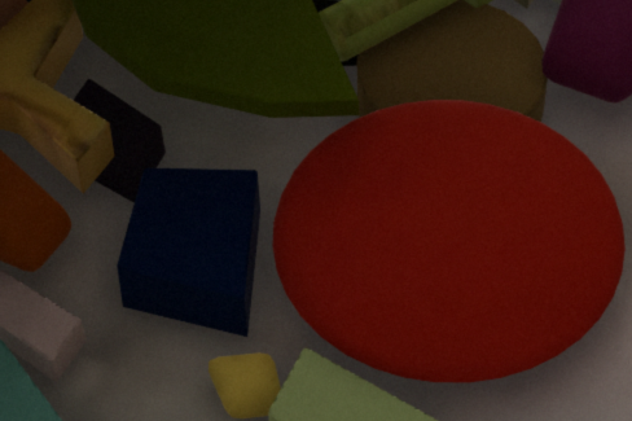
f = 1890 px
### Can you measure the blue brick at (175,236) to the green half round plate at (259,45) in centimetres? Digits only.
2.9

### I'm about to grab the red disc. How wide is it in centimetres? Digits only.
4.7

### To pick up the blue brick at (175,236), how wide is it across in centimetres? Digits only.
1.8

